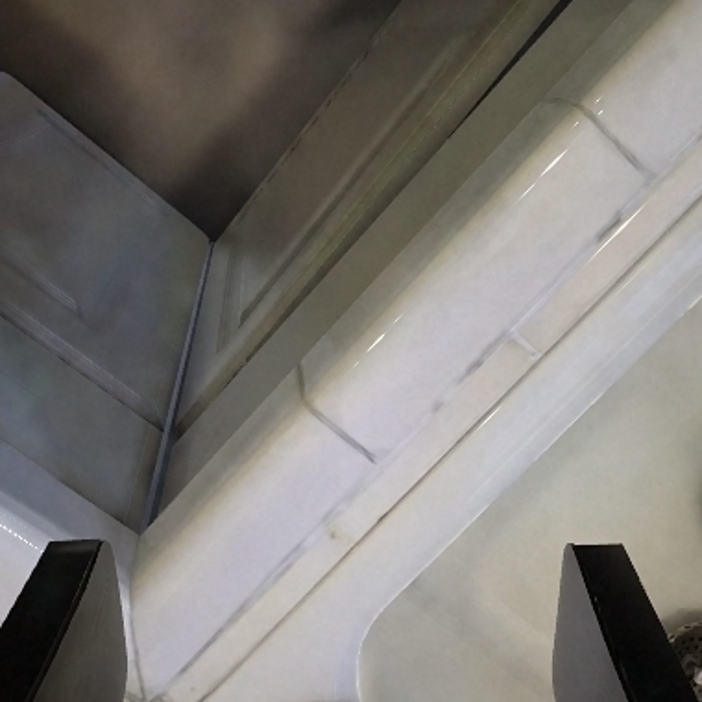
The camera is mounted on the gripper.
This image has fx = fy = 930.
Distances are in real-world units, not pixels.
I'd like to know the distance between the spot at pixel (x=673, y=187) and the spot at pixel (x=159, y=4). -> Roughly 96.0 cm.
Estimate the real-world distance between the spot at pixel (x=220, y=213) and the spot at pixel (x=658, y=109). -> Roughly 95.9 cm.
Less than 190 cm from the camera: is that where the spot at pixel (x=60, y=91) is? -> Yes.
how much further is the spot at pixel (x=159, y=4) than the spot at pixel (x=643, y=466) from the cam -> Roughly 54.7 cm.
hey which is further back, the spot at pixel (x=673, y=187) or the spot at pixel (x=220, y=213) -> The spot at pixel (x=220, y=213).
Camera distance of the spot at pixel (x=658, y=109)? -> Roughly 35.4 cm.
